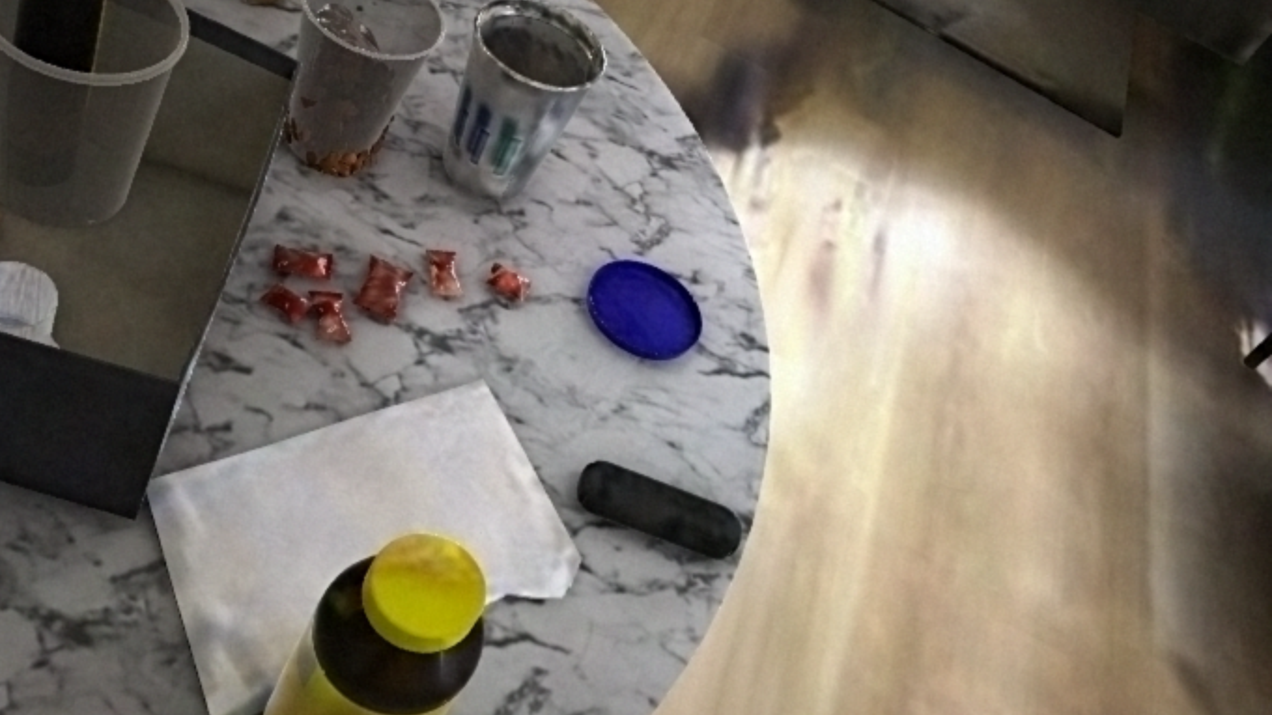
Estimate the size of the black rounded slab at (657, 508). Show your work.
Real size: about 11.0 cm
Edge pixels: (579, 479), (741, 540)
Apparent size = sqrt((741 - 579)^2 + (540 - 479)^2) = 173 px
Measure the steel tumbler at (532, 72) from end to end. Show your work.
Real size: about 14.3 cm
Edge pixels: (503, 199), (549, 3)
Apparent size = sqrt((549 - 503)^2 + (199 - 3)^2) = 201 px
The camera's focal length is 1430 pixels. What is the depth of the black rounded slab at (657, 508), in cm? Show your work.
Depth = focal length * real size / apparent size = 1430 * 11.0 / 173 = 90.9 cm
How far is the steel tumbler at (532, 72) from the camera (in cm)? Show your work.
Depth = focal length * real size / apparent size = 1430 * 14.3 / 201 = 101.7 cm
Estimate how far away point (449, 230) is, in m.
1.013
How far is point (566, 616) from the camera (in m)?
0.838
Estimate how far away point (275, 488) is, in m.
0.820
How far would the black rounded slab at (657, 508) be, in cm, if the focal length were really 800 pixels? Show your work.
Depth = focal length * real size / apparent size = 800 * 11.0 / 173 = 50.9 cm
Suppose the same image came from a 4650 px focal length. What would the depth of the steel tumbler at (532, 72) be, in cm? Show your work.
Depth = focal length * real size / apparent size = 4650 * 14.3 / 201 = 330.8 cm
